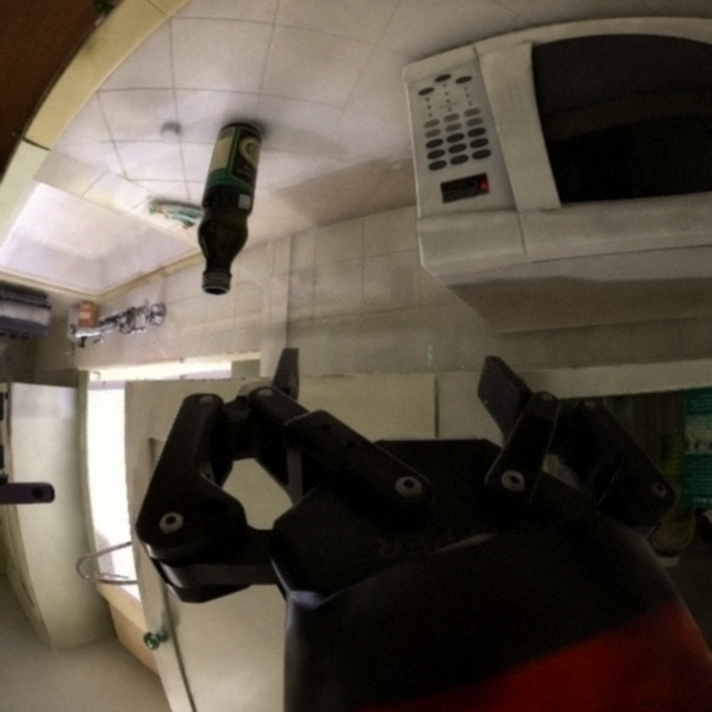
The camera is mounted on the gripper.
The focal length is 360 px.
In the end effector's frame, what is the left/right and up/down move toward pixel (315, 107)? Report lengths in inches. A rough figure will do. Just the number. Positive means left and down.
+2, -8
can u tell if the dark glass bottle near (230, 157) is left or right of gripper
left
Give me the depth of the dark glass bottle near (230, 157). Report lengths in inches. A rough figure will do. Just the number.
15
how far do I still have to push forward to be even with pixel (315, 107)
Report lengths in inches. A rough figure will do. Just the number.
13
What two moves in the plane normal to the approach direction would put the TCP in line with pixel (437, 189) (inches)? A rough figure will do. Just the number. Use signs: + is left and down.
-2, -3
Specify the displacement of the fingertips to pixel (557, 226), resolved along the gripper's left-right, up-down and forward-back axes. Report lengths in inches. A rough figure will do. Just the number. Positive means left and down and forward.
-5, -3, +2
